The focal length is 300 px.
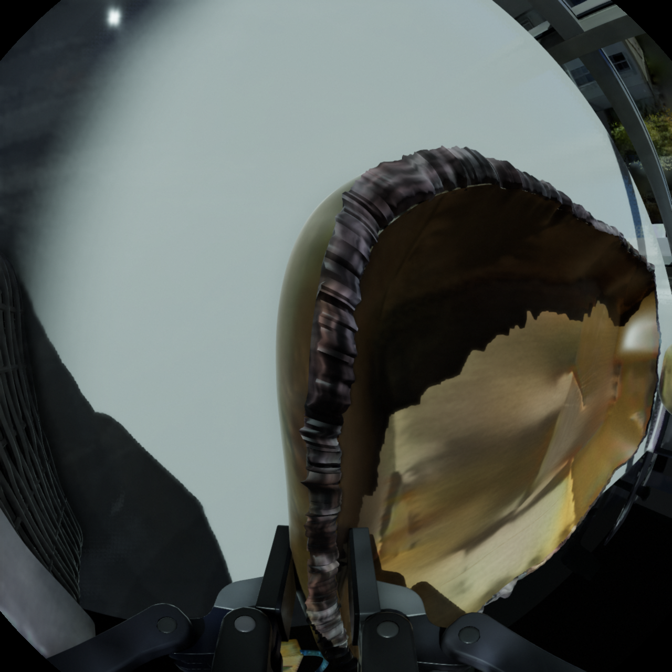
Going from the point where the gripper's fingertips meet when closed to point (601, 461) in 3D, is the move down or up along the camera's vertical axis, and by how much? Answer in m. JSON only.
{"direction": "down", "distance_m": 0.071}

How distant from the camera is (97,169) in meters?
0.082

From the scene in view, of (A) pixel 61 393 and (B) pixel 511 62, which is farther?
(B) pixel 511 62

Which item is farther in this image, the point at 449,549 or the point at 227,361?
the point at 449,549

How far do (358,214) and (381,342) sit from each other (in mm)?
61

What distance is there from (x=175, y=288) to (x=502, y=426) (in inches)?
6.92

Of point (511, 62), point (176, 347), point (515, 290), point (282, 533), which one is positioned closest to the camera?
point (282, 533)

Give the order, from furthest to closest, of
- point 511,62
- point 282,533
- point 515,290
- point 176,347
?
point 511,62
point 515,290
point 176,347
point 282,533

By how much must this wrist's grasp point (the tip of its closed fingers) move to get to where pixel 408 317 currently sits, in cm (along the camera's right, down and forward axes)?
(3.2, -8.2, 2.1)

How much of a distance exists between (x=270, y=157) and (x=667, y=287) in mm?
1212

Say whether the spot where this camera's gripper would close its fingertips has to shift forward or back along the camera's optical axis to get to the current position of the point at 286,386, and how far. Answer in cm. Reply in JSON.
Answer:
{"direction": "back", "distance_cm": 3.1}

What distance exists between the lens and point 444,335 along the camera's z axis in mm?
119

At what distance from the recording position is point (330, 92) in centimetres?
11.4

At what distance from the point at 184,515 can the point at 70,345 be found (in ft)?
0.301

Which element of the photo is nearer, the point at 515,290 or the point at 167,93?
the point at 167,93

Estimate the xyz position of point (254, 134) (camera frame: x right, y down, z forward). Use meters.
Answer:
(-0.035, -0.087, 0.105)

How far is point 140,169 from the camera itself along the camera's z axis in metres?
0.090

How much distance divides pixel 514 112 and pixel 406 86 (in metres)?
0.116

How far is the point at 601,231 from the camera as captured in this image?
0.120m

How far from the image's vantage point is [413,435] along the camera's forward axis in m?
0.118

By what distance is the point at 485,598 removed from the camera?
5.09 inches

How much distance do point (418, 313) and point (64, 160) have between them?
0.549ft

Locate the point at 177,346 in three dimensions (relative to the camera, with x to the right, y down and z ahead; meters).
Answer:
(-0.062, 0.004, 0.106)

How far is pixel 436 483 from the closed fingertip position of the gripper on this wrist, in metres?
0.066

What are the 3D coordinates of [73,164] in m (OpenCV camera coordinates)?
(-0.112, -0.073, 0.077)

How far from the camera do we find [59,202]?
78mm

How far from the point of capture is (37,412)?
0.080m
